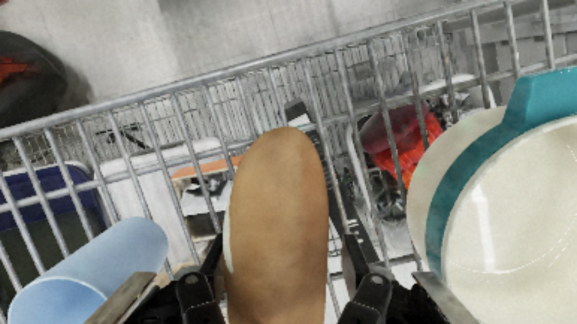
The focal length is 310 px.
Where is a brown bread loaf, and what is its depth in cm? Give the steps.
Location: (265, 281)
Edge pixels: (223, 231), (328, 231)
Span in the image = 328 - 223 = 105 px
Physical span ≈ 5.1 cm
Distance = focal length · physical span / span in the image = 310 · 5.1 / 105 = 15.1 cm
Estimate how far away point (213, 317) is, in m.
0.105
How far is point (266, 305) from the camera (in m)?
0.138
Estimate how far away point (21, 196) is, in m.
0.610
